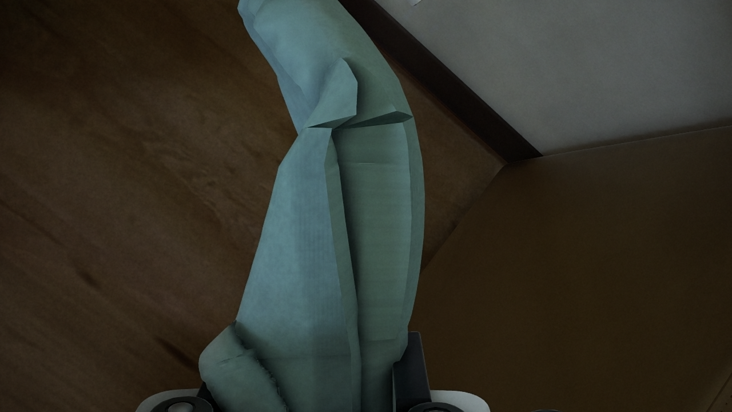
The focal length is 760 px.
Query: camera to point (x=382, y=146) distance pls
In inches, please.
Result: About 6.4 in
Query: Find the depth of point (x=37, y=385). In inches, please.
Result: About 38.7 in
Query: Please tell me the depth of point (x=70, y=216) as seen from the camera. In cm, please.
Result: About 99.8 cm
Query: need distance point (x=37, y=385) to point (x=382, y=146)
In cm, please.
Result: About 95.9 cm
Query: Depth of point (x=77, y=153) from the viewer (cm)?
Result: About 100.1 cm
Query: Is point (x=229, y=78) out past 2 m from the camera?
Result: Nope
